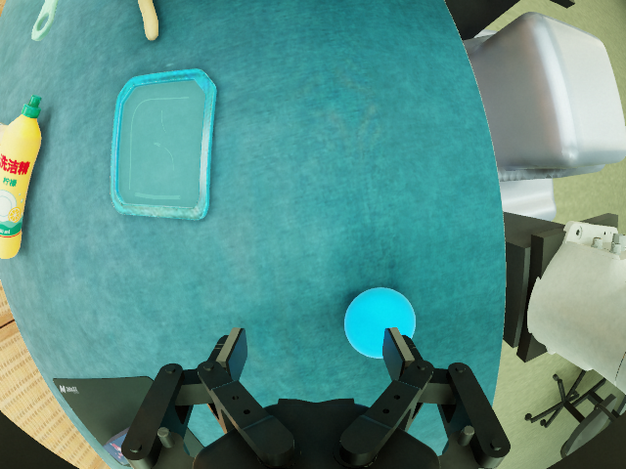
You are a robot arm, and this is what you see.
The clear blue plastic lid at (177,140) has a depth from the camera of 21.8 cm.
Along the camera's viewing axis, the spot at (500,283) is 25.1 cm out.
The range from the camera to the spot at (247,306) is 25.1 cm.
As far as I can tell, the spot at (397,13) is 19.8 cm from the camera.
